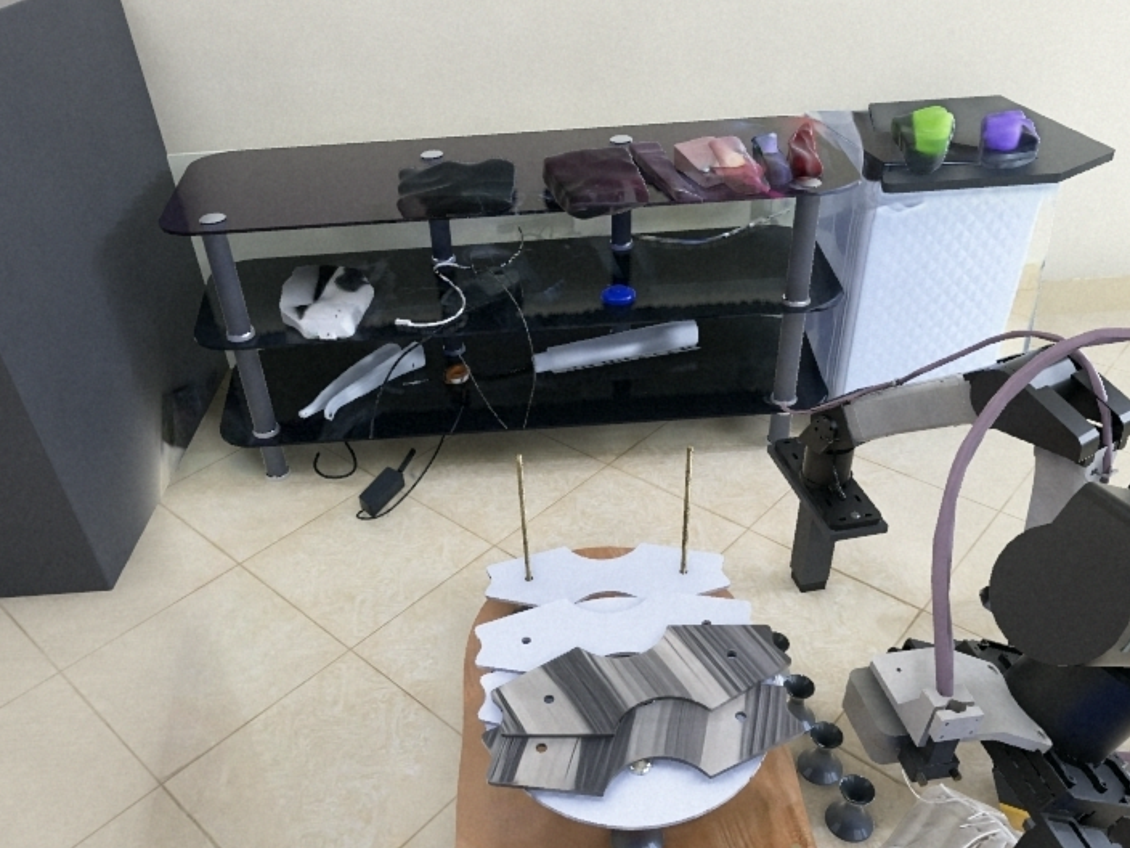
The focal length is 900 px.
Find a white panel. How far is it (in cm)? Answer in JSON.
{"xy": [610, 630], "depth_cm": 95.3}
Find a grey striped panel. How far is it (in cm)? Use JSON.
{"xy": [705, 676], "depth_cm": 88.9}
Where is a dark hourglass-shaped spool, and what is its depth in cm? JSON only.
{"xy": [857, 794], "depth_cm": 100.0}
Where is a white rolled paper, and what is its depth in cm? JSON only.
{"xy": [649, 344], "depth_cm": 170.3}
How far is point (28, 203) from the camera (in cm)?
122.4
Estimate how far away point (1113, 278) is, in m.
1.921
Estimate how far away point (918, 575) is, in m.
1.338
